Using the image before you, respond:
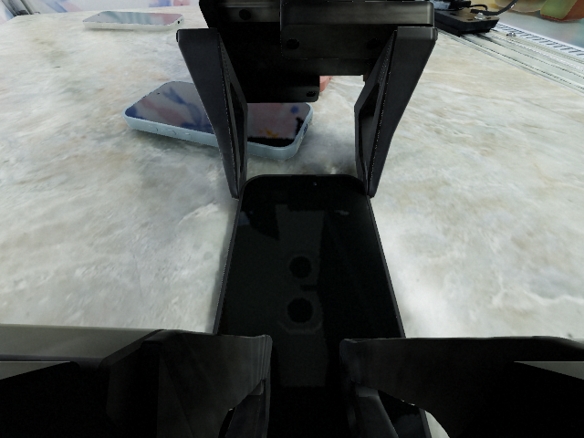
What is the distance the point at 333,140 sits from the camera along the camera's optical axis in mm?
185

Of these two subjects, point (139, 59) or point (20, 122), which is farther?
point (139, 59)

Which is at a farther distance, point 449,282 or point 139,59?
point 139,59

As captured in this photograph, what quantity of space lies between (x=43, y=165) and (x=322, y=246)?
0.210m

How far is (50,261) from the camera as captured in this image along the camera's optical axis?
4.69 inches

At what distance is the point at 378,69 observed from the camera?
0.119 meters

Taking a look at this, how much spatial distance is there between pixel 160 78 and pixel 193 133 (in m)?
0.152

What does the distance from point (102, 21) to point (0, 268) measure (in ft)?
1.501

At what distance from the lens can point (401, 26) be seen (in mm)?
103

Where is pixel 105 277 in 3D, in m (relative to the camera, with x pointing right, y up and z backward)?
(-0.093, -0.029, -0.114)

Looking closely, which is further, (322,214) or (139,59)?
(139,59)

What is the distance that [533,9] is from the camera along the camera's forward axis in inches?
17.03

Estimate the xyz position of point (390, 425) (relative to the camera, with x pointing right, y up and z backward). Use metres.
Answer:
(0.025, -0.053, -0.058)

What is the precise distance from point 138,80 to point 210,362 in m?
0.331

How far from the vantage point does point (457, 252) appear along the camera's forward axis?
0.122 metres

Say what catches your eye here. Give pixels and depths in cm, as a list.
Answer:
- light blue phone case [191,134]: 17.3 cm
- black phone case [234,227]: 11.7 cm

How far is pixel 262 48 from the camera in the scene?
125mm

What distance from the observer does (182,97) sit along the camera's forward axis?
0.203 m
